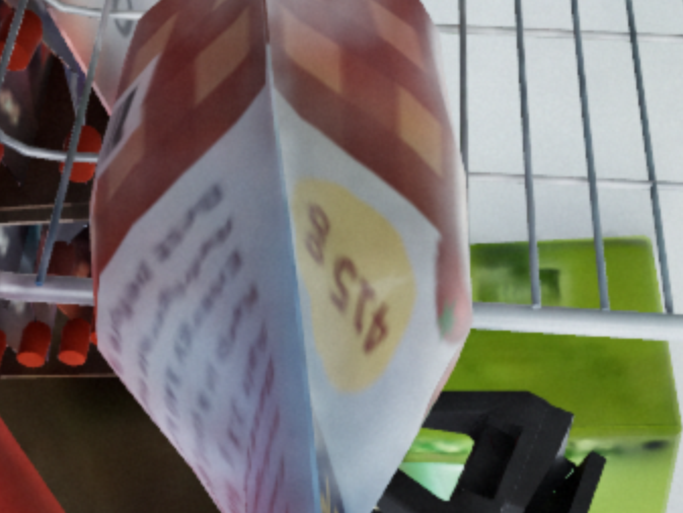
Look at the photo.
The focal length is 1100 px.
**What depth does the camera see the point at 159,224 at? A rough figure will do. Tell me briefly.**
Roughly 16 cm from the viewpoint.

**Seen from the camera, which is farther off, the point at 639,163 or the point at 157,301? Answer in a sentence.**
The point at 639,163 is the more distant one.

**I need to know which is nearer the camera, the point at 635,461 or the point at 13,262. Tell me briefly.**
The point at 13,262.

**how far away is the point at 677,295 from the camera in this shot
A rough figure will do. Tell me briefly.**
155 cm.

